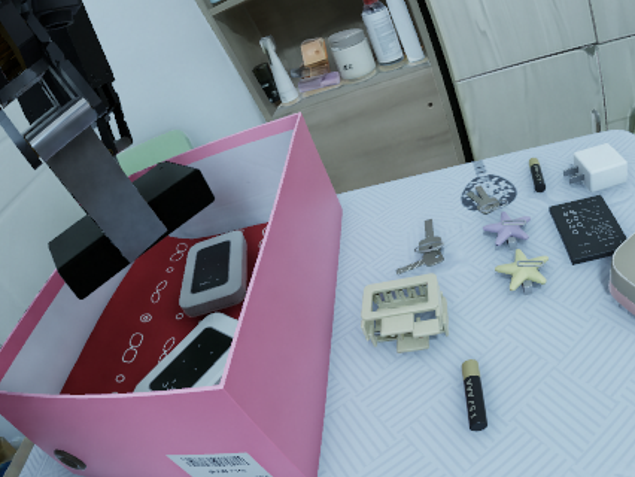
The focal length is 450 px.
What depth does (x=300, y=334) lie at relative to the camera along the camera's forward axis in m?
0.26

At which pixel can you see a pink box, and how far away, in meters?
[257, 430], 0.183 meters

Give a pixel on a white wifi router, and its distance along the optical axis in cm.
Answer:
[204,289], 35.4 cm

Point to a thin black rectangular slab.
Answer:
(594, 219)

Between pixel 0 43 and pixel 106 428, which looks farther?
pixel 106 428

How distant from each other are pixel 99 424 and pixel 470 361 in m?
0.21

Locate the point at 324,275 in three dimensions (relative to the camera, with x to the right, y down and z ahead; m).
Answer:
(0.005, 0.027, 0.333)

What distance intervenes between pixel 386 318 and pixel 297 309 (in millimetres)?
58

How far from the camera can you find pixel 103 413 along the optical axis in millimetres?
193

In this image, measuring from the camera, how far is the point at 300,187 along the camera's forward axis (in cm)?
32.7

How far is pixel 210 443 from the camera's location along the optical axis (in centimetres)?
19.6

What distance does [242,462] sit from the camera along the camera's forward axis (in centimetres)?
20.7

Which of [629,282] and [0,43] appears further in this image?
[629,282]

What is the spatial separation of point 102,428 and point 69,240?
0.10 metres

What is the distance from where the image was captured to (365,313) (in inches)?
11.18

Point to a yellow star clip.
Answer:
(523, 275)

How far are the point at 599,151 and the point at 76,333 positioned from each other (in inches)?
18.16

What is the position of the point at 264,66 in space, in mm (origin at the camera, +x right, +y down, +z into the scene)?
(-133, -447, 1096)

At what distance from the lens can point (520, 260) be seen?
28.7cm

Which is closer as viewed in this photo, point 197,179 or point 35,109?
point 197,179

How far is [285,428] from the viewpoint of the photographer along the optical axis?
0.21 m
